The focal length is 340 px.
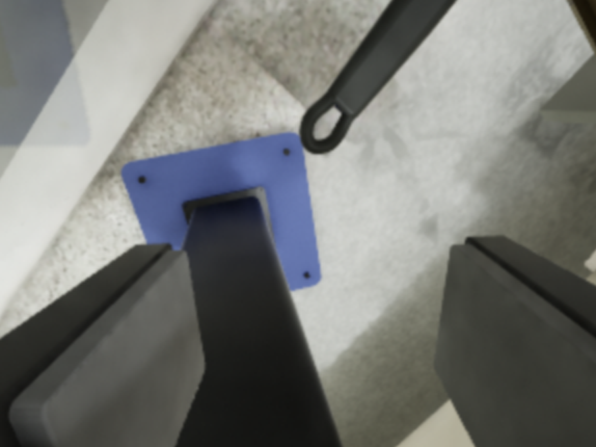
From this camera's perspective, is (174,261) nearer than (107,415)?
No

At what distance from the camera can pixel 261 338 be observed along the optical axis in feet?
1.022

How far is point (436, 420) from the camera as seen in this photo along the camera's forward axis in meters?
0.758

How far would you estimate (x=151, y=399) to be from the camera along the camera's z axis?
0.142 feet

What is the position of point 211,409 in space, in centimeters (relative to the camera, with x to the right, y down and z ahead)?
(-6.6, 14.2, 24.0)

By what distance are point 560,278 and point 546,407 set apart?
17 mm

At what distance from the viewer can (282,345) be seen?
0.974ft

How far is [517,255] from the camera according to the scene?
0.166 feet

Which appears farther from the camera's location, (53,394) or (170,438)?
(170,438)

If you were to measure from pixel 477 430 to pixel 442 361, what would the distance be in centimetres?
1.4

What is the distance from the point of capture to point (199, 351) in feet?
0.210

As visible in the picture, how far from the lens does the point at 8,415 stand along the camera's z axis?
2.6 cm

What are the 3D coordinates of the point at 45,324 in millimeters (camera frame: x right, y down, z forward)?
(-28, 11, 36)

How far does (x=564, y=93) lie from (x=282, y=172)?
53.9cm

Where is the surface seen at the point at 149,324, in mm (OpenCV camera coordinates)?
(-20, 14, 44)

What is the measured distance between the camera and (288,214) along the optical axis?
87.2 centimetres

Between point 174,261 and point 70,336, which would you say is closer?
point 70,336

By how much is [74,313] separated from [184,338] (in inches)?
0.86

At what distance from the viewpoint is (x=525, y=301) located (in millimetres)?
39

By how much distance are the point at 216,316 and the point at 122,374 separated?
338 mm

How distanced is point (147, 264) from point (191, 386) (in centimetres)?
2.5
